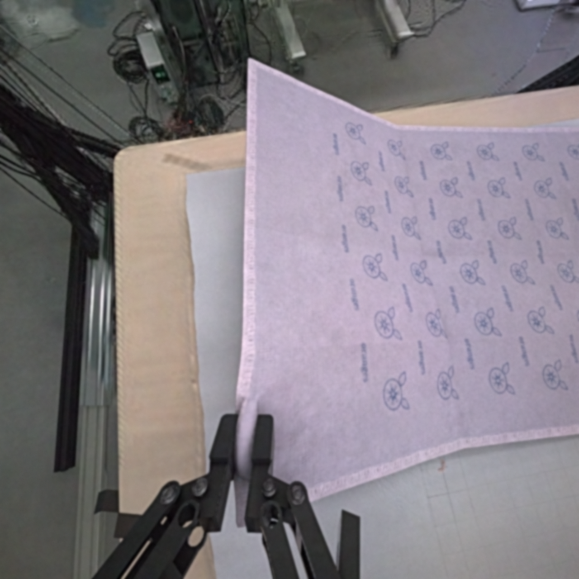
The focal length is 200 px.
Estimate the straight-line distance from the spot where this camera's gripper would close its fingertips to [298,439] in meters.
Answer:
0.04

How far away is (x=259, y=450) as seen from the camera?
0.08 metres

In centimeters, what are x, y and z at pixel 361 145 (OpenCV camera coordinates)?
(7.8, -15.5, 22.0)

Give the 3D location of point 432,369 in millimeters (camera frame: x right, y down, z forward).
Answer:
(121, 68, 173)

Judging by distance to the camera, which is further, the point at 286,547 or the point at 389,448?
the point at 389,448

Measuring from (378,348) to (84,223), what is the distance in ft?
3.75

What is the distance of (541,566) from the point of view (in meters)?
0.18

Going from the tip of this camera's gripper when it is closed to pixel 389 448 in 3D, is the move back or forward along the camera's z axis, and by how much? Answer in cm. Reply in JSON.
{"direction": "forward", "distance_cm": 4.4}

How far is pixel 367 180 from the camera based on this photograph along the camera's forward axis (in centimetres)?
21.1

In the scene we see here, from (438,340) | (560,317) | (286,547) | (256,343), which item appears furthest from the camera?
(560,317)

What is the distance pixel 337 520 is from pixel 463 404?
15.8 centimetres

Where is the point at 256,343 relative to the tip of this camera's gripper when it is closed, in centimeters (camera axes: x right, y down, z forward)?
(0.0, -3.4, 2.2)

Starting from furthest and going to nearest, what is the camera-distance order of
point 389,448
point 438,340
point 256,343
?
point 438,340 → point 389,448 → point 256,343

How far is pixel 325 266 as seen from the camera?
0.17 metres

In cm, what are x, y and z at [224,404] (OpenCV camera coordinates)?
(-6.6, 11.6, 20.7)

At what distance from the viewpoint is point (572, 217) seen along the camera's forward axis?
0.24 metres

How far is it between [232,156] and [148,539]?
343 millimetres

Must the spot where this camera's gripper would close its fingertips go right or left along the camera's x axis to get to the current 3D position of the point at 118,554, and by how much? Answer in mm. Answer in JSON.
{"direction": "left", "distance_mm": 30}

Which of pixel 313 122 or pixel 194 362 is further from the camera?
pixel 194 362

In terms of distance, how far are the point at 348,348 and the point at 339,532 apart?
9.1 centimetres

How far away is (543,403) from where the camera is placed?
0.619 feet

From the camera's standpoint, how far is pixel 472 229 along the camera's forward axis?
0.23 m

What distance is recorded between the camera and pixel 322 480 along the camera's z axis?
12.4cm

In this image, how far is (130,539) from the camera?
6.1 cm

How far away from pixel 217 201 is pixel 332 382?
23.5 cm

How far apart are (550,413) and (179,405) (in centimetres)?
36.3

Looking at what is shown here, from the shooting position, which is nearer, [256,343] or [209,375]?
[256,343]
